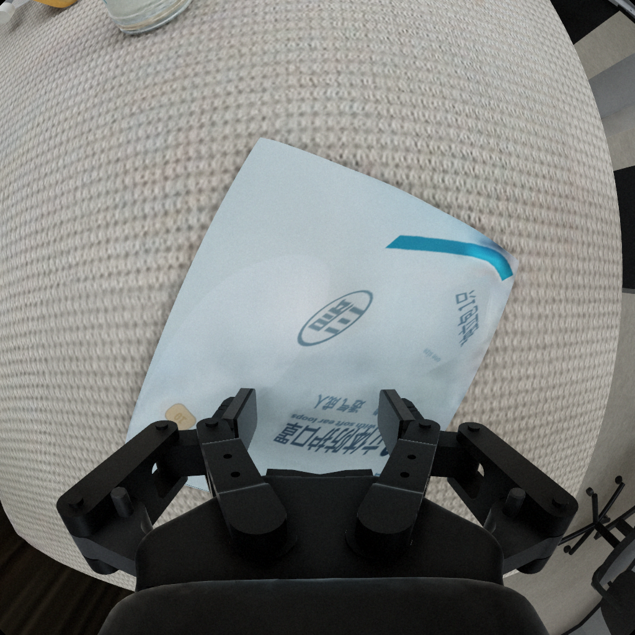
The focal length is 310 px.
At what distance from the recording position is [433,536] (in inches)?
2.07

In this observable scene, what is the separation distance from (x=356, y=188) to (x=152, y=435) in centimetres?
15.3

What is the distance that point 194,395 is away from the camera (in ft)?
0.539

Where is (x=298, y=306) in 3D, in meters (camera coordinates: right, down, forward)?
(-0.010, -0.006, 0.158)

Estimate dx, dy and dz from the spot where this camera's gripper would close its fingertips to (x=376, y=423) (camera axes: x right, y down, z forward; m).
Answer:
(0.035, 0.019, 0.027)

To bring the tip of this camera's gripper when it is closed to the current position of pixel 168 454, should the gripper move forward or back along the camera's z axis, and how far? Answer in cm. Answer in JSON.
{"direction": "back", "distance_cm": 5.5}

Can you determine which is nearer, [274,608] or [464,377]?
[274,608]

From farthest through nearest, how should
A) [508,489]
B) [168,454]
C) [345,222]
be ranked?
[345,222], [168,454], [508,489]

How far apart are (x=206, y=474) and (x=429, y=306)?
0.142 m

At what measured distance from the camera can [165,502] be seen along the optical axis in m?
0.084

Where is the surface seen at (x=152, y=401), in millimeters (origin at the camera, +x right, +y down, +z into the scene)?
(-104, 53, 169)

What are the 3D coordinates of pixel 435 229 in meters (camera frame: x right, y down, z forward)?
(0.068, -0.050, 0.163)

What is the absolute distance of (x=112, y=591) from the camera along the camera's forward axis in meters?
0.342

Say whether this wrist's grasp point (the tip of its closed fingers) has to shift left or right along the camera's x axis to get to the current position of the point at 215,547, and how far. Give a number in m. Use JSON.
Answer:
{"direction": "left", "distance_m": 0.022}

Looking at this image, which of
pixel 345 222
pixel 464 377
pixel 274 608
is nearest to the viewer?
pixel 274 608

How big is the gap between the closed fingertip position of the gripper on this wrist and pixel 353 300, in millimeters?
59

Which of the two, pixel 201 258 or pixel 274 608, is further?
pixel 201 258

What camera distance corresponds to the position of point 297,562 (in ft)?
0.156

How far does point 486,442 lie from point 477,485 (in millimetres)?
20

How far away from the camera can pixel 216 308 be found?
16.1cm

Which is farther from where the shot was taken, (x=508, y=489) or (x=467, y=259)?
(x=467, y=259)

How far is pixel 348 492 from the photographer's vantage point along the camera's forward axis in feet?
0.234

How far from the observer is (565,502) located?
0.162 feet

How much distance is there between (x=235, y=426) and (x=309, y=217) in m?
0.109

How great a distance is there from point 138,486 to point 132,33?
12.08 inches

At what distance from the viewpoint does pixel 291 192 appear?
157mm

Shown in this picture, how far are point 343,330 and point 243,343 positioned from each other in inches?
2.12
